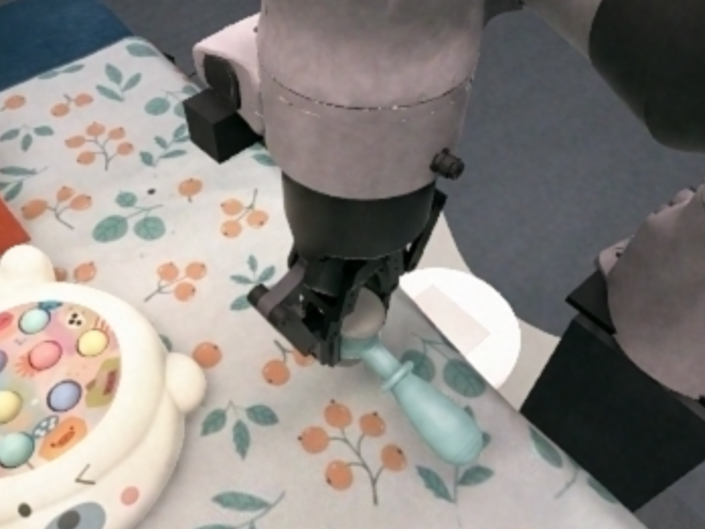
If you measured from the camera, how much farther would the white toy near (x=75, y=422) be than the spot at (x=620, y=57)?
9.5 inches

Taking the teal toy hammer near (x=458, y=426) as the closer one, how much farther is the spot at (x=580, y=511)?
2.7 inches

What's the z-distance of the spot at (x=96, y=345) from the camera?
17.5 inches

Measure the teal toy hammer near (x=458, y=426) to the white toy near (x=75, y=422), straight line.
10.2 inches

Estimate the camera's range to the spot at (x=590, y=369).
22.0 inches

